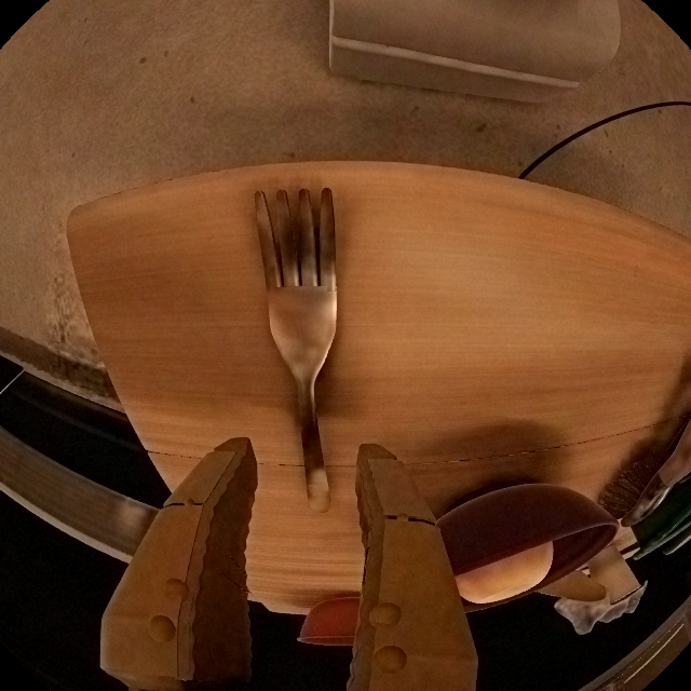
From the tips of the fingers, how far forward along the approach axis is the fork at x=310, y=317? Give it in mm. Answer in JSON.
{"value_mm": 19}
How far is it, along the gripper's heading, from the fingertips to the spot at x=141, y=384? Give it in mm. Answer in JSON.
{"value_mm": 22}
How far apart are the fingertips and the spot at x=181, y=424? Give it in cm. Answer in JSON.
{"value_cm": 7.5}
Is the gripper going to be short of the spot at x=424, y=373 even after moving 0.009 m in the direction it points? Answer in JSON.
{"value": true}
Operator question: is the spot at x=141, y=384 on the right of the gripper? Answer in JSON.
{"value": false}
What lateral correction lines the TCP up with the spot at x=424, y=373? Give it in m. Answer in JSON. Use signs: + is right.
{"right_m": 0.049}
